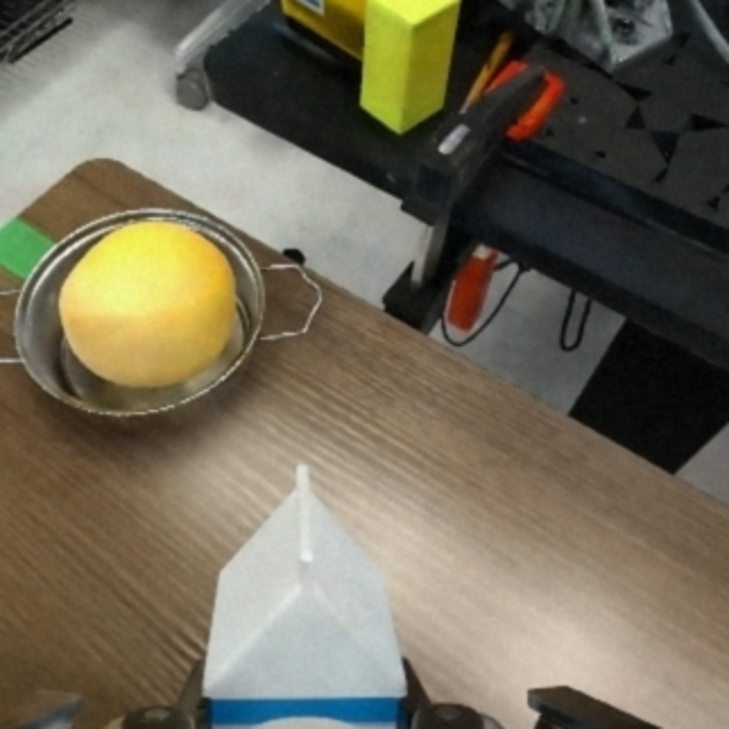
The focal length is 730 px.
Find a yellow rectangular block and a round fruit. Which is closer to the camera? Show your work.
Yellow rectangular block: pixel (408, 28), depth: about 30.6 cm
Round fruit: pixel (184, 318), depth: about 26.1 cm
Depths: 26.1 < 30.6
Closer: round fruit
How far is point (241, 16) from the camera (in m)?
1.39
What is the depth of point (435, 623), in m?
0.26
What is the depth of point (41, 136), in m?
1.40
